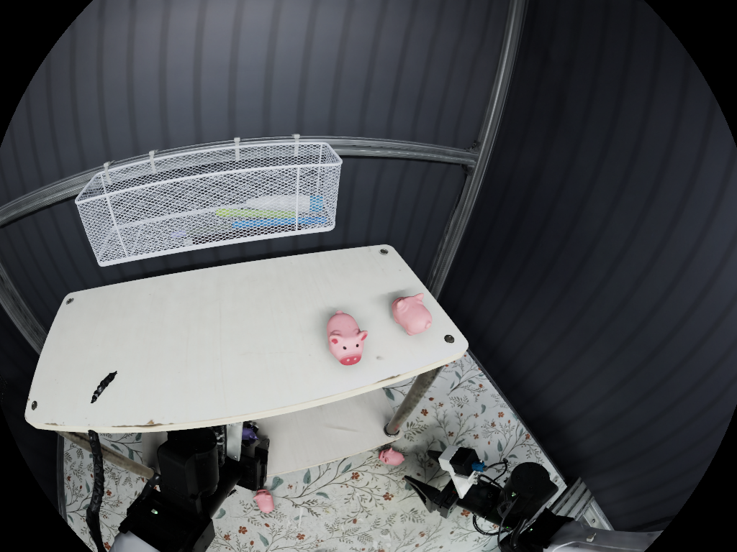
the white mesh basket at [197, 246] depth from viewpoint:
31.5 centimetres
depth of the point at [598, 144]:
31.2 centimetres
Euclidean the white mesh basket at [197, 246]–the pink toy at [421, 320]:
30.3 centimetres
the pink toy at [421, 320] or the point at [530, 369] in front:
the pink toy at [421, 320]
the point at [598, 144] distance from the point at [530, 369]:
51.6 centimetres
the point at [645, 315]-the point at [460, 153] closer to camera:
the point at [645, 315]
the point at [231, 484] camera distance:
24.1 centimetres
